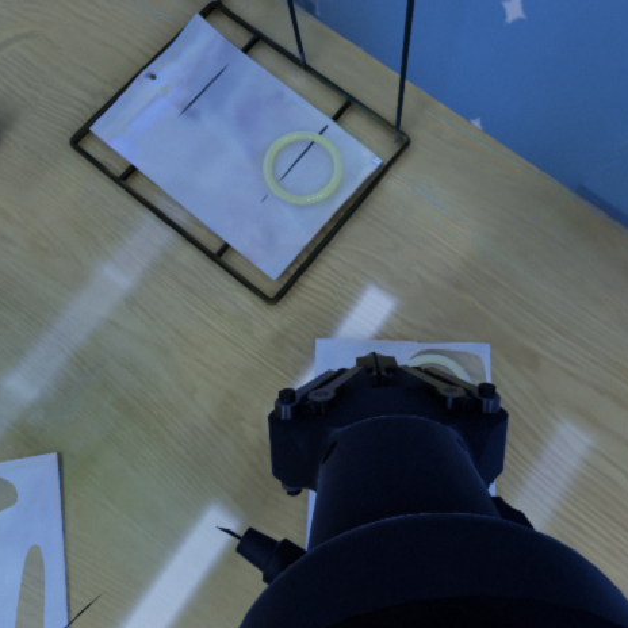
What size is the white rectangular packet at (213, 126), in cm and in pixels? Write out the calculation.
Physical span ≈ 24.0 cm
Edge pixels: (144, 69), (328, 220)
Span in pixels = √((328 - 144)² + (220 - 69)²) = 238 px
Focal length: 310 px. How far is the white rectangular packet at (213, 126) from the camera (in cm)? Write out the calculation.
Distance from the camera = focal length × physical span / span in pixels = 310 × 24.0 / 238 = 31.3 cm
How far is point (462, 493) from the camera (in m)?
0.065
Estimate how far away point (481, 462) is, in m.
0.108
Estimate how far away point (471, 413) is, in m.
0.121
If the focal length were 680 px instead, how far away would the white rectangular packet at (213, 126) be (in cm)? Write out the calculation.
Distance from the camera = focal length × physical span / span in pixels = 680 × 24.0 / 238 = 68.6 cm
